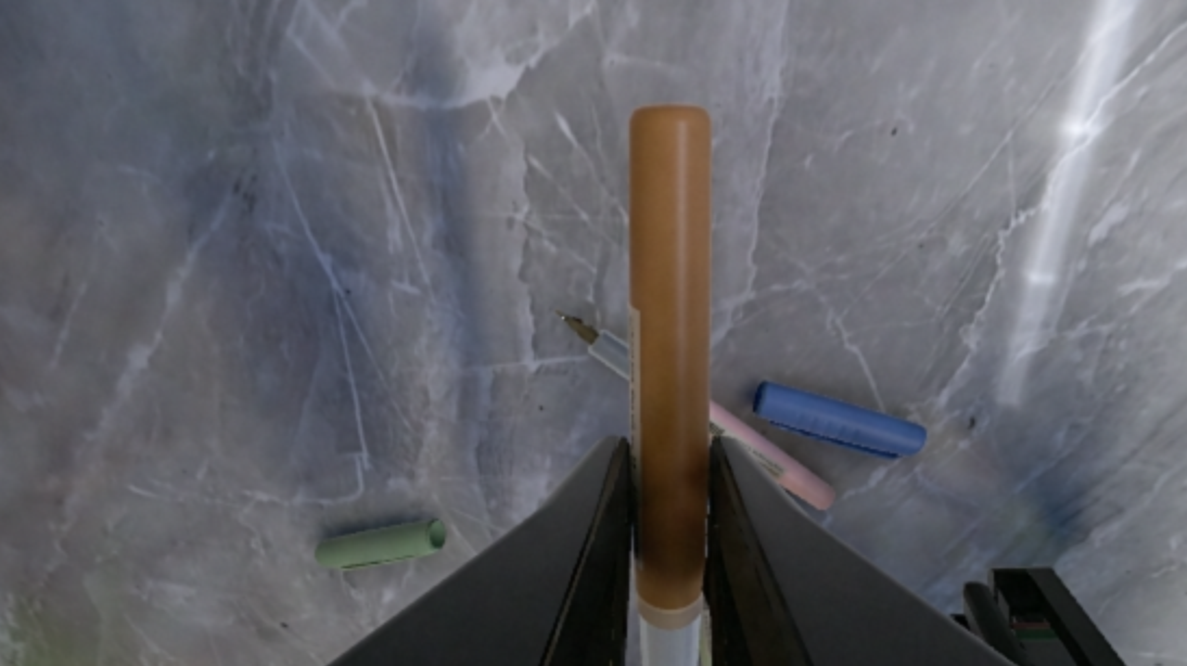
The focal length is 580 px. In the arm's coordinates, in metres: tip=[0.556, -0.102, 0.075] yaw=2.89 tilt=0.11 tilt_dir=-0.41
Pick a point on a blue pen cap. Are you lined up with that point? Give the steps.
Blue pen cap: at (869, 439)
Going straight down, the gripper lands at: (701, 256)
Gap right in the image ≈ 0.062 m
Gap up in the image ≈ -0.059 m
Image right, in the arm's axes = (cos(yaw), sin(yaw)) = (cos(2.89), sin(2.89)) = (-0.969, 0.249)
Image up, in the arm's axes = (-sin(yaw), cos(yaw)) = (-0.249, -0.969)
Move = gap right × image right + gap up × image up = 0.062 × (-0.969, 0.249) + (-0.059) × (-0.249, -0.969) = (-0.045, 0.073) m
Goal = tip + move = (0.556, -0.102) + (-0.045, 0.073) = (0.511, -0.029) m
Length of the move = √((-0.045)² + 0.073²) = 0.086 m
Lined up (within 0.02 m)? 0.086 ≥ 0.02, so no
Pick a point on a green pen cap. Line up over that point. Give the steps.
Green pen cap: at (400, 541)
Going straight down, the gripper lands at: (701, 256)
Gap right in the image ≈ -0.125 m
Gap up in the image ≈ -0.129 m
Image right, in the arm's axes = (cos(yaw), sin(yaw)) = (cos(2.89), sin(2.89)) = (-0.969, 0.249)
Image up, in the arm's axes = (-sin(yaw), cos(yaw)) = (-0.249, -0.969)
Move = gap right × image right + gap up × image up = -0.125 × (-0.969, 0.249) + (-0.129) × (-0.249, -0.969) = (0.153, 0.094) m
Goal = tip + move = (0.556, -0.102) + (0.153, 0.094) = (0.709, -0.008) m
Length of the move = √(0.153² + 0.094²) = 0.180 m
Already lined up (within 0.02 m)? 0.180 ≥ 0.02, so no
